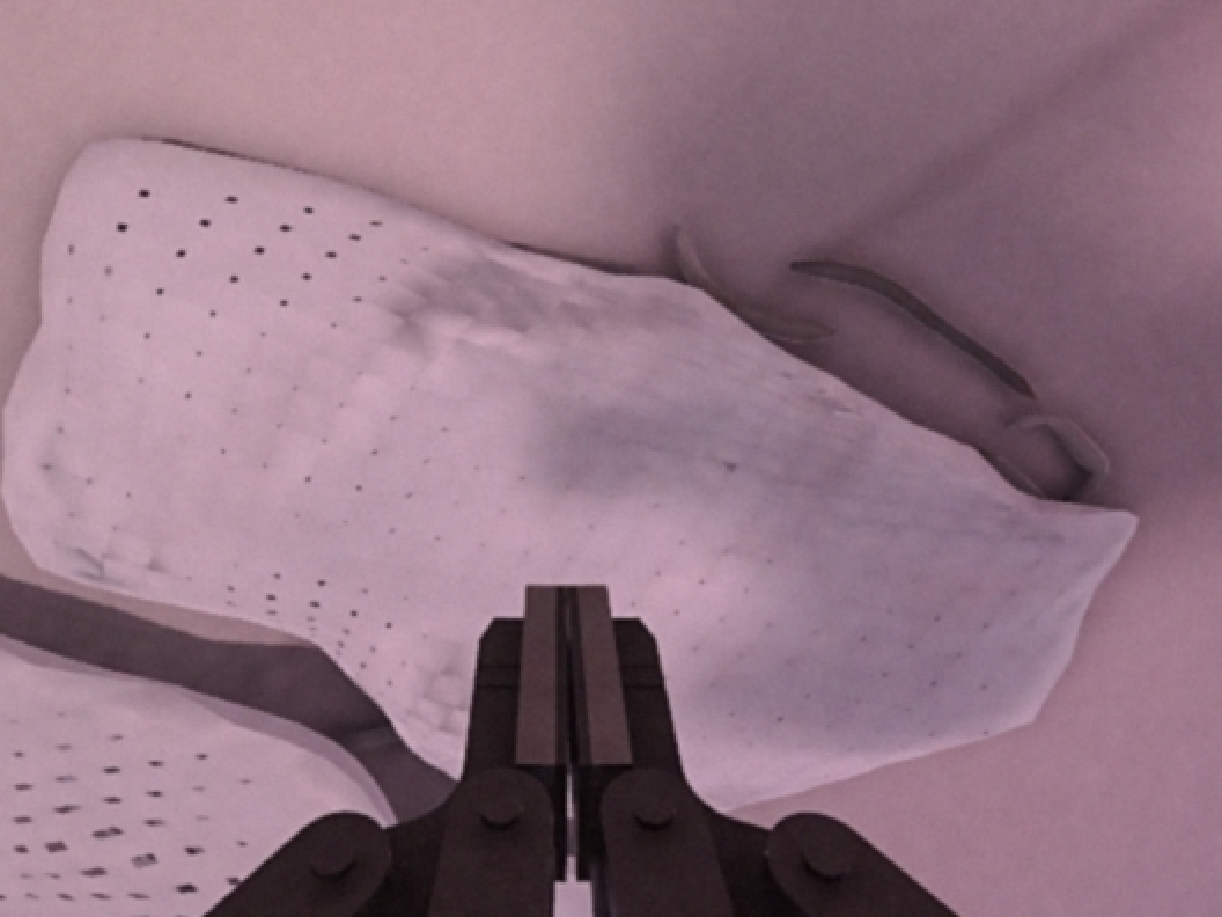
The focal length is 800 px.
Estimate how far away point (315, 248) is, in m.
0.185
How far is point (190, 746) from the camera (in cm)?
22.7
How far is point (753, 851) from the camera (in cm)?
9.4
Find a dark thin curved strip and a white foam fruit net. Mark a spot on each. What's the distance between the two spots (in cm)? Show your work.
Dark thin curved strip: pixel (829, 269), depth: about 19.9 cm
White foam fruit net: pixel (707, 387), depth: about 19.1 cm
Offset in the image plane: about 4.3 cm
Depth offset = 19.9 - 19.1 = 0.8 cm
Total distance = sqrt(offset in the image plane^2 + depth offset^2) = sqrt(4.3^2 + 0.8^2) = 4.4 cm
